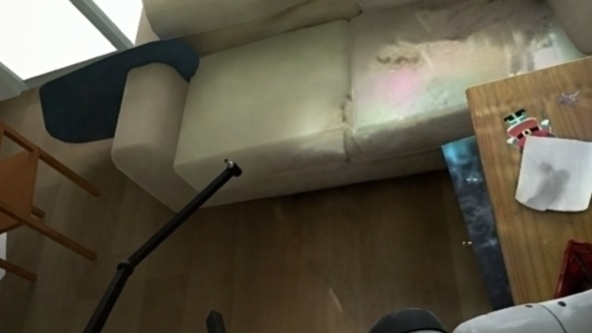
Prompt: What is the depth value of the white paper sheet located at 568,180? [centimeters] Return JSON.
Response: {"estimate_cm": 108}

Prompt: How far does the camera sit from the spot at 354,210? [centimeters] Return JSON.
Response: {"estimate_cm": 231}

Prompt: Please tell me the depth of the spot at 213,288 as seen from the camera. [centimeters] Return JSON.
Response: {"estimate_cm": 239}

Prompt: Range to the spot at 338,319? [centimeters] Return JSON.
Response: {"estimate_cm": 211}

